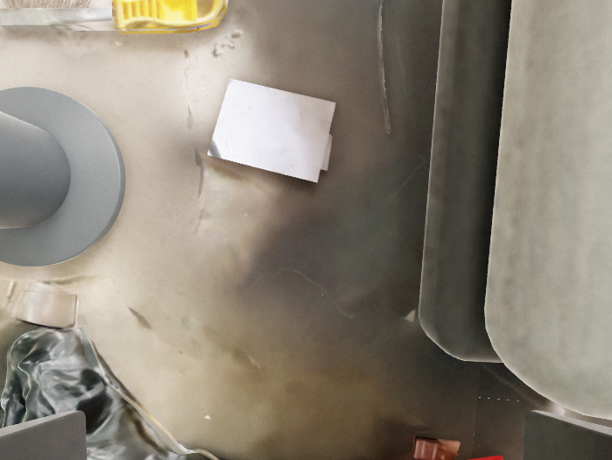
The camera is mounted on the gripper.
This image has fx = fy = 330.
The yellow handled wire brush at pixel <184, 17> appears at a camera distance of 29 centimetres.
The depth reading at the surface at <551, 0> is 16 centimetres.
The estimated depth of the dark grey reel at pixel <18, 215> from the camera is 24 centimetres.
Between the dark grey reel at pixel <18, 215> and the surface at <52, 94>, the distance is 12 centimetres.
